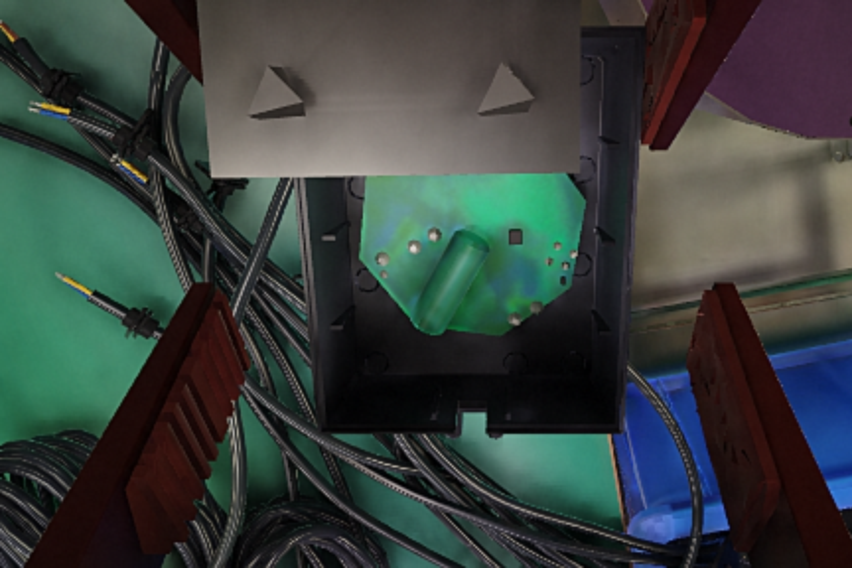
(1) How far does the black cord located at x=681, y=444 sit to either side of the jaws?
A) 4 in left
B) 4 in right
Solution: B)
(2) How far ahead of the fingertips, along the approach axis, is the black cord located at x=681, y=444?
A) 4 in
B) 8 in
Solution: A)
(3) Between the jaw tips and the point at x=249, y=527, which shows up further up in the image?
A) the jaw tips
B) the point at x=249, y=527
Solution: A)
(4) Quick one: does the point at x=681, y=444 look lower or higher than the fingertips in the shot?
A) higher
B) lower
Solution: B)
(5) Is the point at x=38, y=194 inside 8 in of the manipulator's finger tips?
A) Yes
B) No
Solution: B)
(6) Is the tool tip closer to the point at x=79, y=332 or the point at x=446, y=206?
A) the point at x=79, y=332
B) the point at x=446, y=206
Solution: B)
